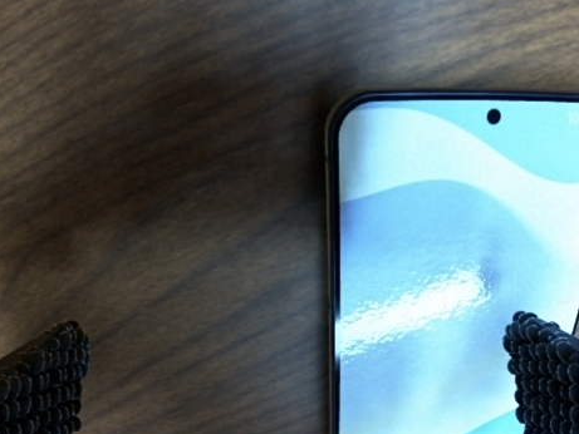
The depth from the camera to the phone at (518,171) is 102 millimetres.
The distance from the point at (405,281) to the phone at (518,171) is 38 millimetres.
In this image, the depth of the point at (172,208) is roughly 112 millimetres.
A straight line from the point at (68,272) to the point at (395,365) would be 92 millimetres long.
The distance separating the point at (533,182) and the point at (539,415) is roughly 54 millimetres.
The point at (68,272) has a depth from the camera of 118 millimetres.
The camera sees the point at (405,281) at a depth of 112 millimetres.
